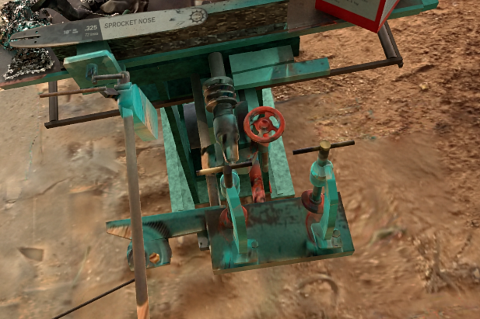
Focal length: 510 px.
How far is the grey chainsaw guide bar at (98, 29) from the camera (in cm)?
135.2
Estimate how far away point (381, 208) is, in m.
2.091
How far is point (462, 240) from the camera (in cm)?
198.9
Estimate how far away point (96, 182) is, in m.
2.334
